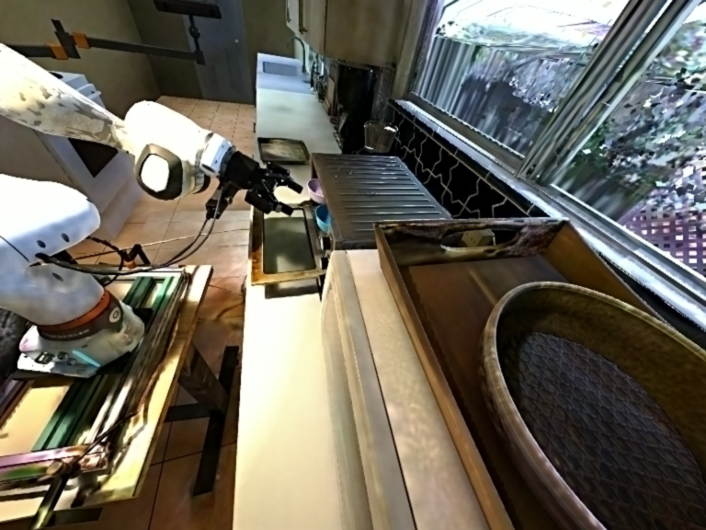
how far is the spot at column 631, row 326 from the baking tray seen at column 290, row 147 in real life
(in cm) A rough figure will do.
Roughly 147 cm

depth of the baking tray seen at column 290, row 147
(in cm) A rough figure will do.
Roughly 135 cm

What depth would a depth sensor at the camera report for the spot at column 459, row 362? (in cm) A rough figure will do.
Roughly 26 cm

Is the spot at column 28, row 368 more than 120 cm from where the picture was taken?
Nope

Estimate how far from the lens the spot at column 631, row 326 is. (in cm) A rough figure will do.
Roughly 27 cm

